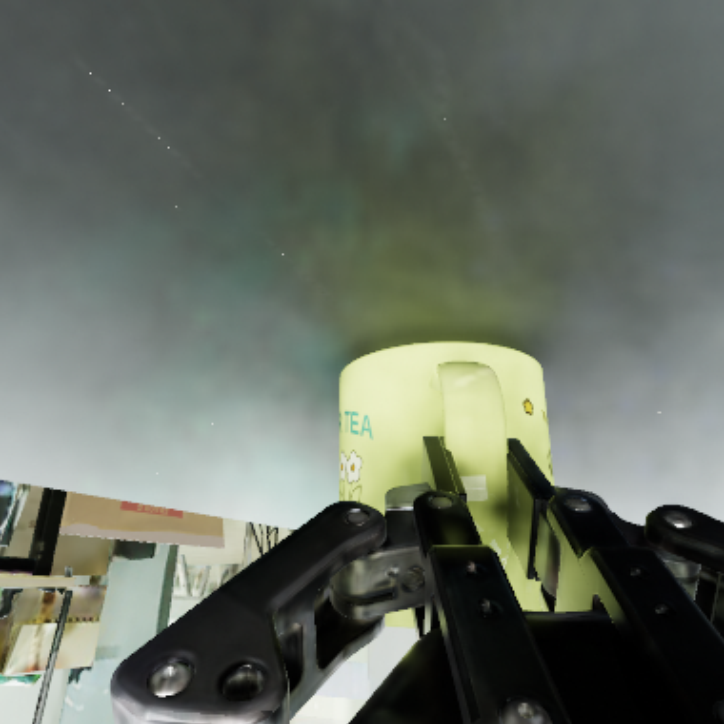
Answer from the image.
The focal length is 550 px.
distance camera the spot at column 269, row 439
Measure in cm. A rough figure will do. It's 34 cm away.
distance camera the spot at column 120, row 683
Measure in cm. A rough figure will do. It's 7 cm away.
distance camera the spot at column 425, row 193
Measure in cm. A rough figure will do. It's 14 cm away.
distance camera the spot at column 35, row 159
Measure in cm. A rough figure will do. It's 12 cm away.
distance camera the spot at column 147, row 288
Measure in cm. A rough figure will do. It's 18 cm away.
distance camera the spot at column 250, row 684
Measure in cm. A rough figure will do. It's 8 cm away.
